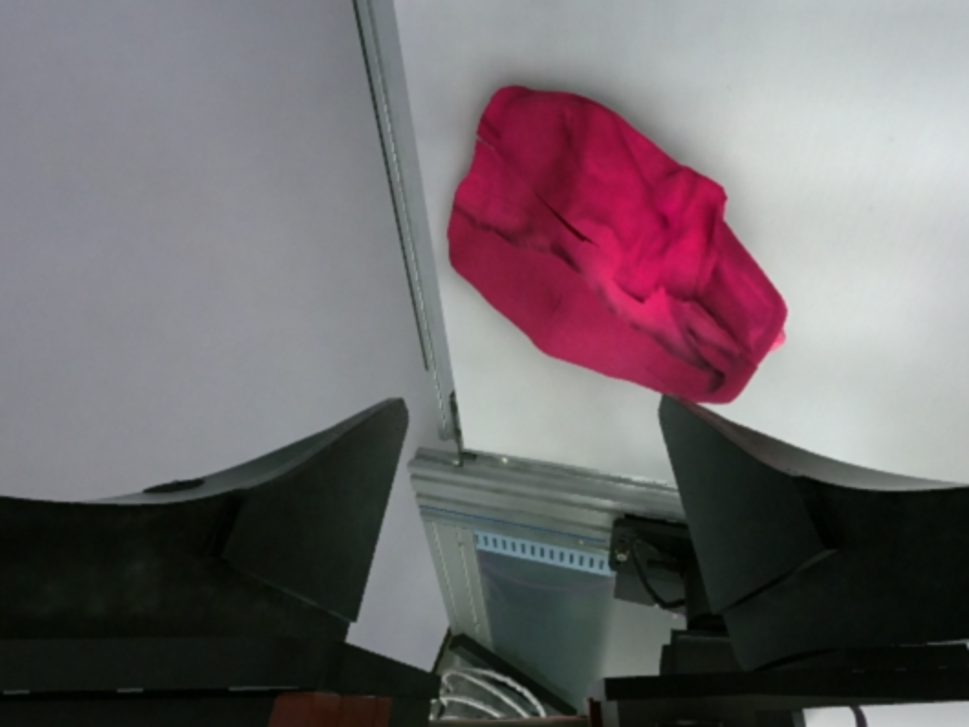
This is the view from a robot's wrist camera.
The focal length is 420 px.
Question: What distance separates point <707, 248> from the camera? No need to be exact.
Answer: 0.22 m.

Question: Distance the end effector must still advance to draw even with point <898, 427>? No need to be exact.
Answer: 0.06 m.

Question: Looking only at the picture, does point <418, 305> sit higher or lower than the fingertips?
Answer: Higher.

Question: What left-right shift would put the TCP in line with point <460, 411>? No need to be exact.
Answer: Left 0.07 m.

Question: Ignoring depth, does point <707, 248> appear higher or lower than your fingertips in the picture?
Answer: Higher.

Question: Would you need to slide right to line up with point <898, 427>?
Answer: Yes.

